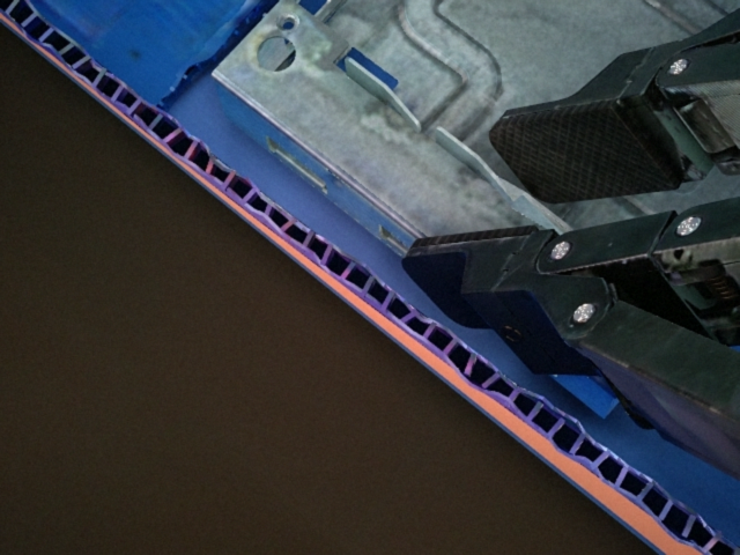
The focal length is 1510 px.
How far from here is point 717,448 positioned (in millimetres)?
212

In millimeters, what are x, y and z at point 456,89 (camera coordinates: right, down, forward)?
(20, -43, 342)

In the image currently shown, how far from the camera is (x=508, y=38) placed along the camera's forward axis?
13.59 inches

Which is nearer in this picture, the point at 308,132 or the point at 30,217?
the point at 308,132

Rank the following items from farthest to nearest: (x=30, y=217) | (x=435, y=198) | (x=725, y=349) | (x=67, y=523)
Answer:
(x=30, y=217) > (x=67, y=523) > (x=435, y=198) > (x=725, y=349)

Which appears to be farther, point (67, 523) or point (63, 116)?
point (63, 116)

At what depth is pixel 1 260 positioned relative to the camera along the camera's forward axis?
35.8cm

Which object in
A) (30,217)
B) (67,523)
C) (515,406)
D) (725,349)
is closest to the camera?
(725,349)

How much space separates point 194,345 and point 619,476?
14.5 cm

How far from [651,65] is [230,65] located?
9.2cm

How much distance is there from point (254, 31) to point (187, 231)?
0.056 meters

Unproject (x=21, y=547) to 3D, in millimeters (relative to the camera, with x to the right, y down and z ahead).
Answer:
(-77, 59, 333)

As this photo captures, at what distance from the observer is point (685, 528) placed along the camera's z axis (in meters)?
0.223

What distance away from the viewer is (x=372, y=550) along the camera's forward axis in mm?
326

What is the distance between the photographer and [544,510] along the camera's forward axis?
0.326m

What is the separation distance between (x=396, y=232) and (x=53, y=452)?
0.094 meters

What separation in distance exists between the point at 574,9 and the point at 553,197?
5.9 cm

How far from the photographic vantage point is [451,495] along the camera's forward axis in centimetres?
32.9

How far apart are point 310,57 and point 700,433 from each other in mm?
142

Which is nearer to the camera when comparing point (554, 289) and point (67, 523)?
point (554, 289)

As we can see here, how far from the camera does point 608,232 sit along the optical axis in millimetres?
246

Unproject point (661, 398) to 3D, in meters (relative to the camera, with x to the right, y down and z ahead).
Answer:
(0.041, 0.017, 0.214)

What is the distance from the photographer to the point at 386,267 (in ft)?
1.086
